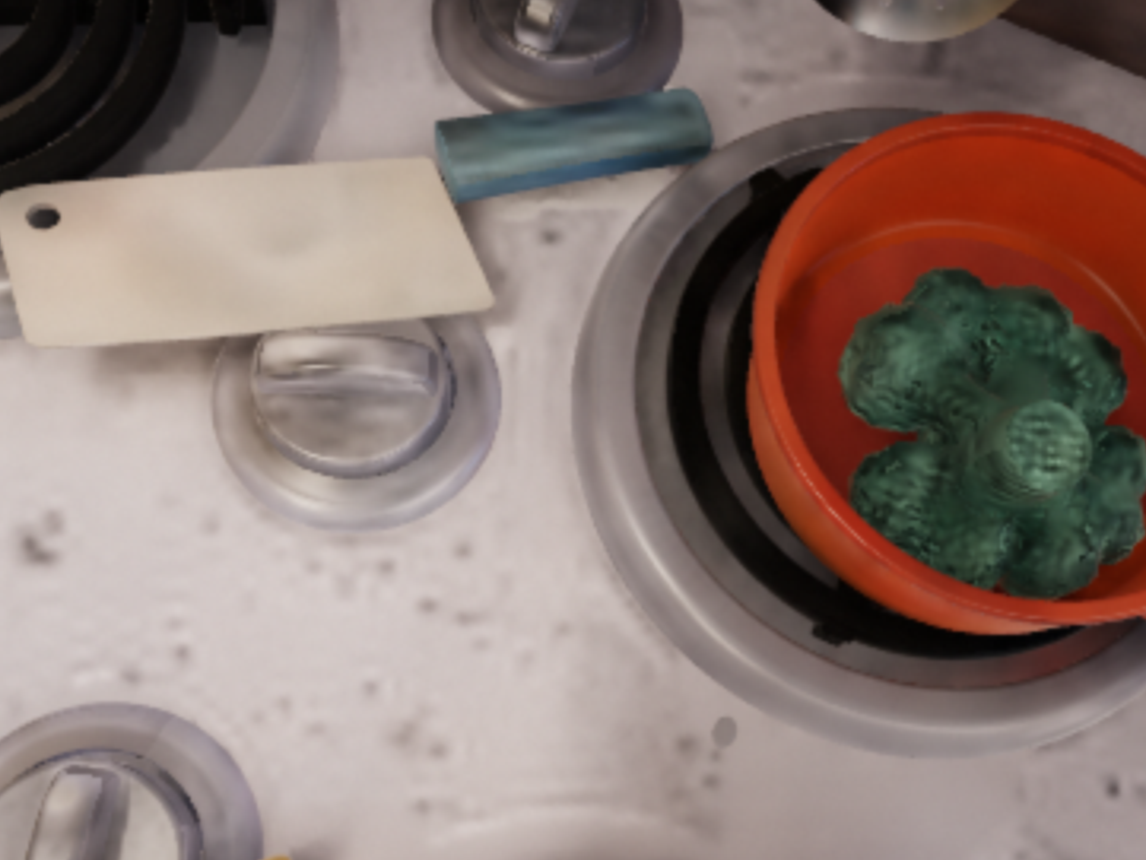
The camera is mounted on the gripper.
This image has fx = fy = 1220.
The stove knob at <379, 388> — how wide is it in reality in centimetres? 3.5
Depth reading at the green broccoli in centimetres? 20.6
